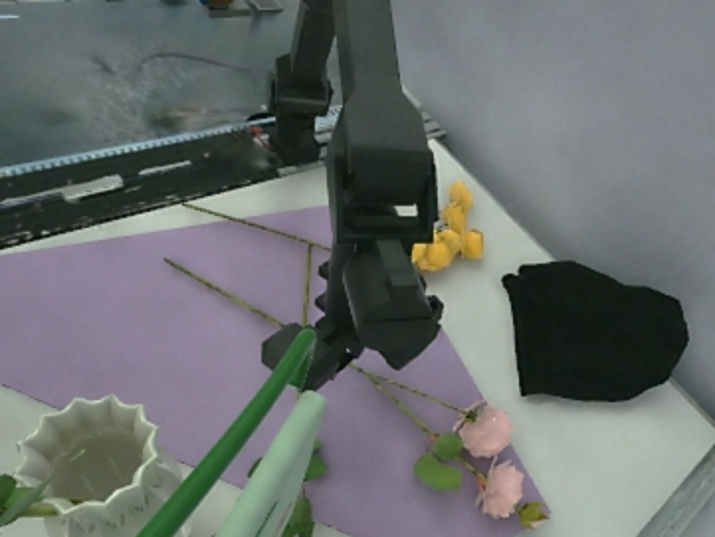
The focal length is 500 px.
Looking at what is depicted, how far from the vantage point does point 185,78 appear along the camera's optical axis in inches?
36.95

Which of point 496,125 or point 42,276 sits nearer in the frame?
point 42,276

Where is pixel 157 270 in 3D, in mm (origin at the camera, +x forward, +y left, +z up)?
(680, 243, -7)

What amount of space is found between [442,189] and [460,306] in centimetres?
25.2

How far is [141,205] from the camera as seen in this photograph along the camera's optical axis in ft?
2.43

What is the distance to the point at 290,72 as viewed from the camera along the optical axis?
70.4 centimetres

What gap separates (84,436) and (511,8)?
2.602ft

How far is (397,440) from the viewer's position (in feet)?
1.89

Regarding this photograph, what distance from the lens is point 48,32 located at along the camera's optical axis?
0.95 m

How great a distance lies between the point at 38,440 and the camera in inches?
11.97

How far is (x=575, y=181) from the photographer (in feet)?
2.54

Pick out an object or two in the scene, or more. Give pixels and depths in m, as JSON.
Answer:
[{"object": "pink rose stem", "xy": [504, 484], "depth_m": 0.515}, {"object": "yellow rose stem", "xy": [434, 254], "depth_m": 0.719}, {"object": "green printed cloth", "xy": [252, 532], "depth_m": 0.202}]

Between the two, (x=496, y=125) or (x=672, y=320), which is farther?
(x=496, y=125)

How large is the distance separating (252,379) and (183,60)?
63.5cm

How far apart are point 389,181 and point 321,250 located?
38.8cm

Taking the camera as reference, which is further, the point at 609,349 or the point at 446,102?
the point at 446,102

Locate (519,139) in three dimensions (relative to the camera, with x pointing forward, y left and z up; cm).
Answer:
(84.7, -28.4, 21.8)

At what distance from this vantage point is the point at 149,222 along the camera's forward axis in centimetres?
73.0
